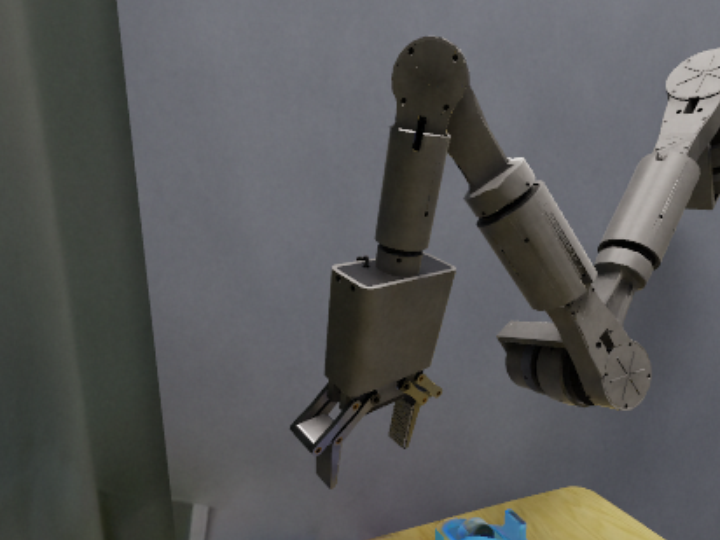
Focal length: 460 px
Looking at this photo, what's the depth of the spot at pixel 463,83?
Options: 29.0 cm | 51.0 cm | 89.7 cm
29.0 cm
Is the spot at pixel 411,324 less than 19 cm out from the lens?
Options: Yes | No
No
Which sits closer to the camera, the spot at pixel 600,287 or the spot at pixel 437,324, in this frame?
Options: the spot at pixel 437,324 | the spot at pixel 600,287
the spot at pixel 437,324
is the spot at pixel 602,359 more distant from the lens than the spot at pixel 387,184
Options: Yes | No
Yes
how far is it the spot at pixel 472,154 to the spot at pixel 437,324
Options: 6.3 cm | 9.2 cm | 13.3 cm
13.3 cm
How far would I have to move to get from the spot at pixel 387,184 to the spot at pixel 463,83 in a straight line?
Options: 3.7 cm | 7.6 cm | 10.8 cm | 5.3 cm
7.6 cm
